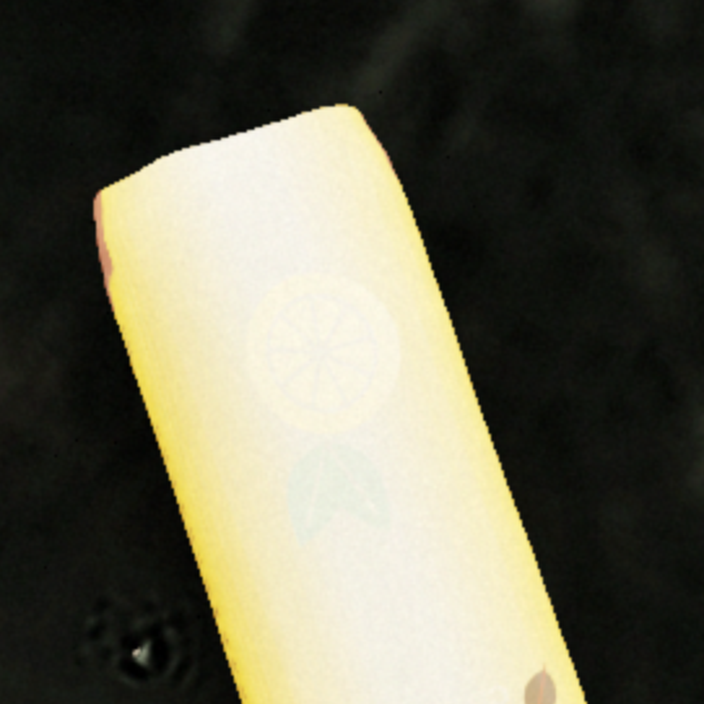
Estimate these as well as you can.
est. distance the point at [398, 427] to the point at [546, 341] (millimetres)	77
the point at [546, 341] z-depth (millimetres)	344
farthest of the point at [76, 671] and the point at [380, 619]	point at [76, 671]
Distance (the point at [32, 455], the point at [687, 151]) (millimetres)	160
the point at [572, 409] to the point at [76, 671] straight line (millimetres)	122
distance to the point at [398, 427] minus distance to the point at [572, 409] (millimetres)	-65
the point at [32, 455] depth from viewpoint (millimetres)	330
